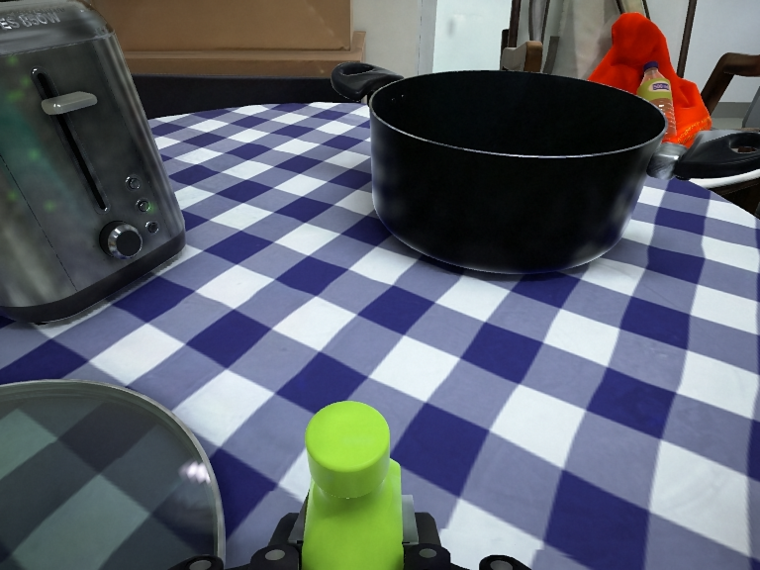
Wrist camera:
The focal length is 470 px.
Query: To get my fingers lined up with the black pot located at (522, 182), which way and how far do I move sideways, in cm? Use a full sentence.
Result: The off-center distance of the black pot located at (522, 182) from the gripper centerline is 10.4 cm to the right.
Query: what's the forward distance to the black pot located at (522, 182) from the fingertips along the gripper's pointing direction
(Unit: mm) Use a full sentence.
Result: Ignoring sideways offset, the black pot located at (522, 182) is ahead of the fingertips along the gripper's axis by 138 mm.
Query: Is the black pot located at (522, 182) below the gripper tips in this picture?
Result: No.
